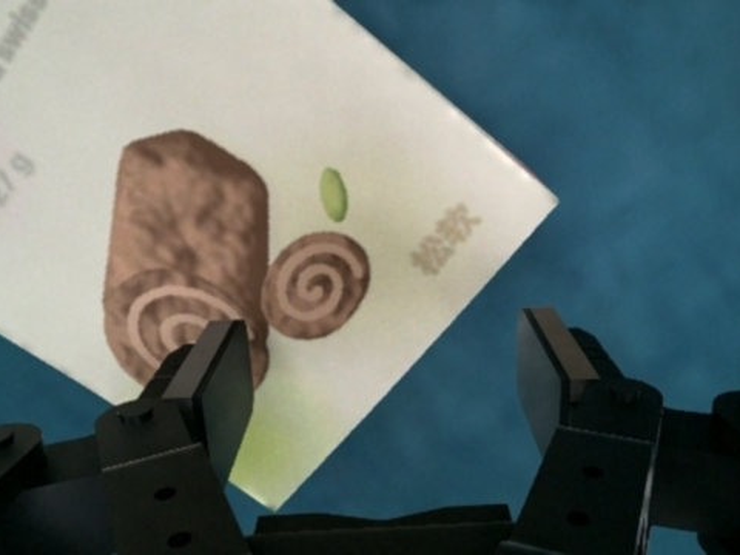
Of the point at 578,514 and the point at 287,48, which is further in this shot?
the point at 287,48

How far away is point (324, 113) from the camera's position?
5.75 inches

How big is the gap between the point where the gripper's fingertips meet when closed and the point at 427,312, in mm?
15

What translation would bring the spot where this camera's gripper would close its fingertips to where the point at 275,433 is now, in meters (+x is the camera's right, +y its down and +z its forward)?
(-0.025, 0.019, 0.016)

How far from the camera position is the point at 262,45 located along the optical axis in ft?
0.467

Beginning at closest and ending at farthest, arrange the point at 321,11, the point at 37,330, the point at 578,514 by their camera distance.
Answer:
the point at 578,514
the point at 321,11
the point at 37,330

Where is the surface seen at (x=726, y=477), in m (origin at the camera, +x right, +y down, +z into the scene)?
(0.052, 0.029, 0.101)

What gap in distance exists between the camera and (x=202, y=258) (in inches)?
6.16

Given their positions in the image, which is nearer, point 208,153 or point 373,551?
point 373,551

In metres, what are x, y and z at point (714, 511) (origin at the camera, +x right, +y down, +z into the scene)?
(0.051, 0.035, 0.104)

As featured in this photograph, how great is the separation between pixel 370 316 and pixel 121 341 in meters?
0.056

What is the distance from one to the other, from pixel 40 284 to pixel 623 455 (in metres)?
0.128

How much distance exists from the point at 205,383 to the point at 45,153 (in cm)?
6.4

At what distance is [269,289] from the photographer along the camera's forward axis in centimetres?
15.8

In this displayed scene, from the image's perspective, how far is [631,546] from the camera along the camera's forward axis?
70 mm

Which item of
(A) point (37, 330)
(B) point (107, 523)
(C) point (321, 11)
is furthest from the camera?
(A) point (37, 330)

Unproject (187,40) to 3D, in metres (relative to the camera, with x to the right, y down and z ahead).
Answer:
(-0.036, -0.046, 0.143)

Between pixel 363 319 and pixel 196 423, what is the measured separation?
0.165ft

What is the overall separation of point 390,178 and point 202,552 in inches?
3.66

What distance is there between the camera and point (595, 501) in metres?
0.077

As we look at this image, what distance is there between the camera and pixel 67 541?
10.7 cm

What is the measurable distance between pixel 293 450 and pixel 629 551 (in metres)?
0.111

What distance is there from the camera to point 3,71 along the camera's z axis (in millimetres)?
146

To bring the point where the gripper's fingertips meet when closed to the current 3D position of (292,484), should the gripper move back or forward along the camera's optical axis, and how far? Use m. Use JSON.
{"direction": "forward", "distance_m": 0.020}

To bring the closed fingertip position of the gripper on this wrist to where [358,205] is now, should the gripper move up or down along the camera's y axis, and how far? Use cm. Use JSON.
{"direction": "up", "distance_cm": 3.3}

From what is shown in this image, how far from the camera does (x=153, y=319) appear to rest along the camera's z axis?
16.1 cm

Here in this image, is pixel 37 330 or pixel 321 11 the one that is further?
pixel 37 330
